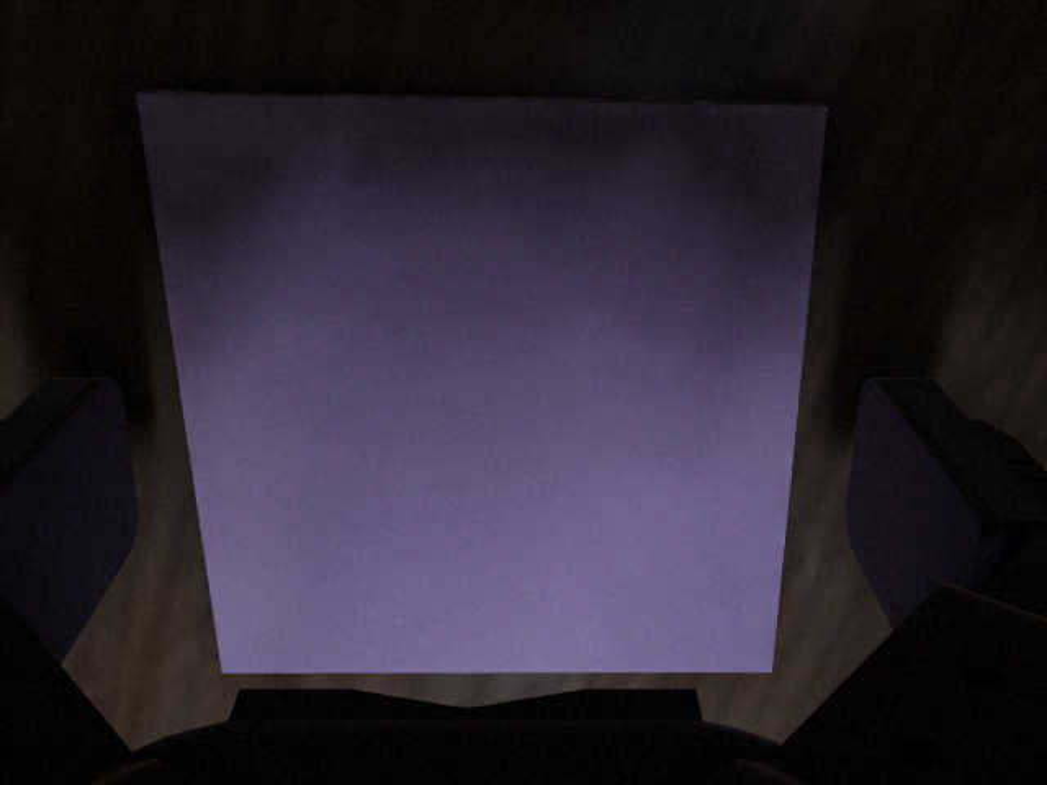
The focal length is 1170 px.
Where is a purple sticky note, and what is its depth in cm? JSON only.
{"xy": [350, 350], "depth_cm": 14.4}
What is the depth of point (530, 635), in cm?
15.9
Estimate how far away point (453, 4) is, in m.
0.13
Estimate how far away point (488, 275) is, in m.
0.14
